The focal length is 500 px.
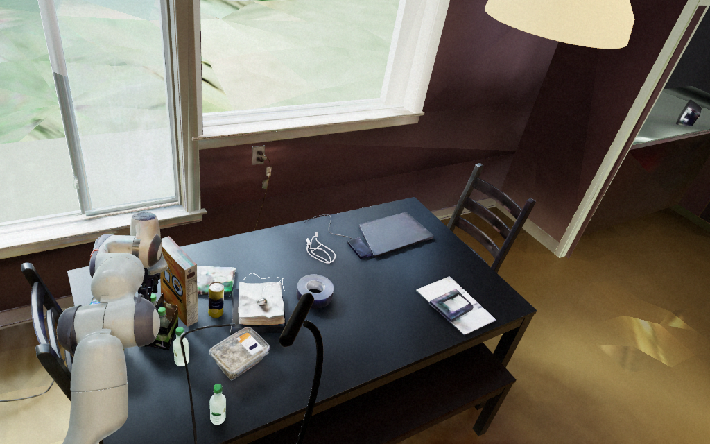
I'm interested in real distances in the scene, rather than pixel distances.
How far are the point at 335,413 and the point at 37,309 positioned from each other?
3.733ft

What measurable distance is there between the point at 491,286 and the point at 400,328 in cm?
56.7

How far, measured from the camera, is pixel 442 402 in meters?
2.15

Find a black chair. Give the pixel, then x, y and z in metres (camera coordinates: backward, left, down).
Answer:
(58,366), at (-1.418, 0.840, 0.410)

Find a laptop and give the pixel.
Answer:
(374, 234)

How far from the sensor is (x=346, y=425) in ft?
6.52

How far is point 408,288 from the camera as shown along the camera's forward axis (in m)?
2.25

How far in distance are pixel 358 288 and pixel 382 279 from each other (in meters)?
0.14

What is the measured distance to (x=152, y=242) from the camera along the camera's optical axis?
1.51 metres

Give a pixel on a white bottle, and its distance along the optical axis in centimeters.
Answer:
(217, 419), 157.0 centimeters

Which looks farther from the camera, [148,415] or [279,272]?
[279,272]

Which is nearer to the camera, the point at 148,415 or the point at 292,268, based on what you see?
the point at 148,415

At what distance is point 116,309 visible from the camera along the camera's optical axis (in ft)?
3.79

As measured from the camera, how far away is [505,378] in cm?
230.5

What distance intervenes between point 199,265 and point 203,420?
2.427ft

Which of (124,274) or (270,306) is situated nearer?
(124,274)

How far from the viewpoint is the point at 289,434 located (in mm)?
1920

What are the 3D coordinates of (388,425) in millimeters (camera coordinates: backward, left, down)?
(-2017, -136, 820)

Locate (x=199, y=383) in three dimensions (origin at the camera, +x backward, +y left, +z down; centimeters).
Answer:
(-169.8, 52.8, 54.7)

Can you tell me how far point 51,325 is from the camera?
1.67 meters
